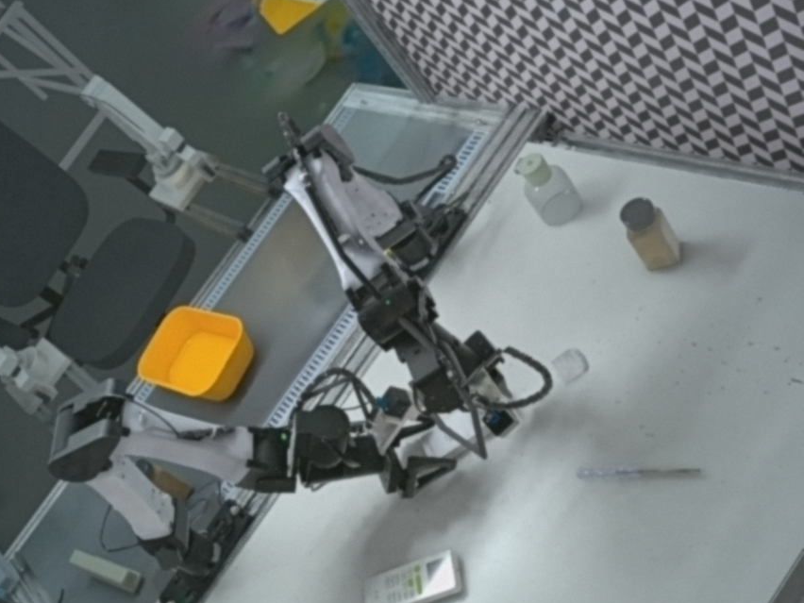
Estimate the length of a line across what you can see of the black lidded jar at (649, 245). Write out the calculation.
Real span ~ 5.8 cm
Edges: (636, 253), (673, 231)
Apparent span = sqrt((673 - 636)**2 + (253 - 231)**2) = 43 px
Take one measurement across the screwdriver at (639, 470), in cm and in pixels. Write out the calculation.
Real span ~ 14.6 cm
Edges: (575, 473), (700, 469)
Apparent span = sqrt((700 - 575)**2 + (473 - 469)**2) = 125 px
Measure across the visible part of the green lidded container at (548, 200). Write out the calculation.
Real span ~ 6.8 cm
Edges: (534, 210), (573, 183)
Apparent span = sqrt((573 - 534)**2 + (210 - 183)**2) = 47 px
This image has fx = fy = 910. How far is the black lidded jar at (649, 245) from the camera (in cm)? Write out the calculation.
Distance = focal length * real span / apparent span = 910 * 5.8 / 43 = 122.7 cm
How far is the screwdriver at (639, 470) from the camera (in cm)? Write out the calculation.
Distance = focal length * real span / apparent span = 910 * 14.6 / 125 = 106.3 cm
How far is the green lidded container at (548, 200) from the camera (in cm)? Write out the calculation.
Distance = focal length * real span / apparent span = 910 * 6.8 / 47 = 131.7 cm
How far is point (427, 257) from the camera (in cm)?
149.0
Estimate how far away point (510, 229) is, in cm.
143.7
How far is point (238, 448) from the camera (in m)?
1.197
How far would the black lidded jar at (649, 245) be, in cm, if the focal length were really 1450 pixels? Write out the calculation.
Distance = focal length * real span / apparent span = 1450 * 5.8 / 43 = 195.6 cm
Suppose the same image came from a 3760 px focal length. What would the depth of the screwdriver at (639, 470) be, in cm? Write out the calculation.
Distance = focal length * real span / apparent span = 3760 * 14.6 / 125 = 439.2 cm
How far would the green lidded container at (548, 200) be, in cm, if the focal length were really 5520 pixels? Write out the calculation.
Distance = focal length * real span / apparent span = 5520 * 6.8 / 47 = 798.6 cm
